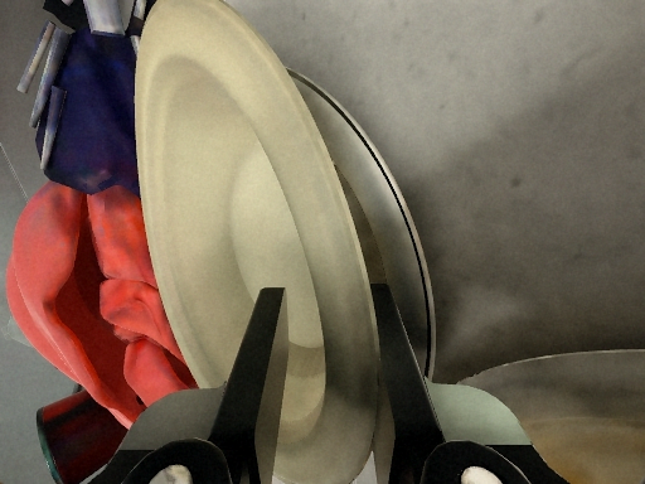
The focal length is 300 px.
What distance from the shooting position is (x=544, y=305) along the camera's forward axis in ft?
0.229

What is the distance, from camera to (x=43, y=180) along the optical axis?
1.414 ft

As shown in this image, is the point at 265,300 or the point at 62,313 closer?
the point at 265,300

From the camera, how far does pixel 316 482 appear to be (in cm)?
7.8

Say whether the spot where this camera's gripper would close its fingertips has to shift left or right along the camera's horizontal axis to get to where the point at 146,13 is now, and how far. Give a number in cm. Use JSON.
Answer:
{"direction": "left", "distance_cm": 9.3}

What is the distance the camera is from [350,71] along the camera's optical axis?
91 mm

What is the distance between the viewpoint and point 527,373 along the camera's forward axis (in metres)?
0.061

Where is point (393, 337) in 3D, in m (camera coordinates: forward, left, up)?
(0.054, -0.013, -0.017)

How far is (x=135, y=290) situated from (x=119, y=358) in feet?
0.620

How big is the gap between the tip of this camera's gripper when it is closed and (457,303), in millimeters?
40

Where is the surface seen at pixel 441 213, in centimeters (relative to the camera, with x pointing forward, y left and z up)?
(8.2, -3.3, 0.8)

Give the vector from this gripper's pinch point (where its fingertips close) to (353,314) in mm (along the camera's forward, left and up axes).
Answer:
(-28, -5, 8)

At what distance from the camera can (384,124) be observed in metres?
0.087

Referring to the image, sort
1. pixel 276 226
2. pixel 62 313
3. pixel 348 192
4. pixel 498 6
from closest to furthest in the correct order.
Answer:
pixel 498 6, pixel 348 192, pixel 276 226, pixel 62 313

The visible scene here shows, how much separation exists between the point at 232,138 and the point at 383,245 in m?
0.083

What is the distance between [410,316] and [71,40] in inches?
8.58

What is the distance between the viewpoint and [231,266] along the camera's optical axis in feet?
0.535

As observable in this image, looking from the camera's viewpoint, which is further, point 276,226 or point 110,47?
point 110,47

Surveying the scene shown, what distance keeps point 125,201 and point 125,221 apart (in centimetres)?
1.3

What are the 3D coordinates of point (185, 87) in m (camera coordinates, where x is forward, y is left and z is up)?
(0.097, 0.045, 0.050)

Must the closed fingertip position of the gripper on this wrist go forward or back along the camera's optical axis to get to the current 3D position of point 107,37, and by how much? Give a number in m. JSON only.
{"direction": "forward", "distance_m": 0.082}

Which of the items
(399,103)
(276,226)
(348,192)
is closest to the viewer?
(399,103)

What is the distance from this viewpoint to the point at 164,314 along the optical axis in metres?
0.175

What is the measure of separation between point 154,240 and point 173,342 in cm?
6.1

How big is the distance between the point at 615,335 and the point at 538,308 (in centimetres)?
1.4

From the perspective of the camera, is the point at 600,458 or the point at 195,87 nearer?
the point at 600,458

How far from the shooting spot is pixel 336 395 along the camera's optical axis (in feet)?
0.199
